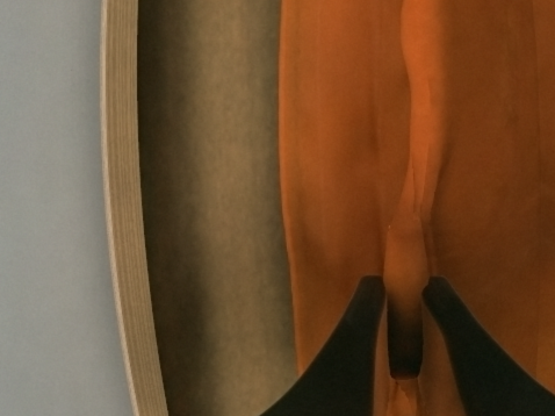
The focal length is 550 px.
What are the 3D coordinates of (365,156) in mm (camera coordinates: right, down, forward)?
(27, -16, 168)

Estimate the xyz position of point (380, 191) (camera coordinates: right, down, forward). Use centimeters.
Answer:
(3.2, -0.5, 17.0)

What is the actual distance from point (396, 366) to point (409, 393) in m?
0.021

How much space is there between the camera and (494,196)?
0.144m

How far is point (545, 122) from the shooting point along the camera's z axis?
6.98 inches

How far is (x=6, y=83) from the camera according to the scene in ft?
0.470

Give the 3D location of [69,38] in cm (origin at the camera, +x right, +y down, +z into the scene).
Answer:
(-6.2, -4.8, 14.9)

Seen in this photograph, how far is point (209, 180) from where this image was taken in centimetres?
16.0

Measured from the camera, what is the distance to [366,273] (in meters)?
0.172

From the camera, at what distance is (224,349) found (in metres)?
0.165

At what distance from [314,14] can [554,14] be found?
0.096 m

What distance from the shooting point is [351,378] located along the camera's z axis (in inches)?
3.12

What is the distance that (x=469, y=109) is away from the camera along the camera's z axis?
5.01 inches

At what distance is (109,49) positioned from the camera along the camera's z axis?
0.428 ft
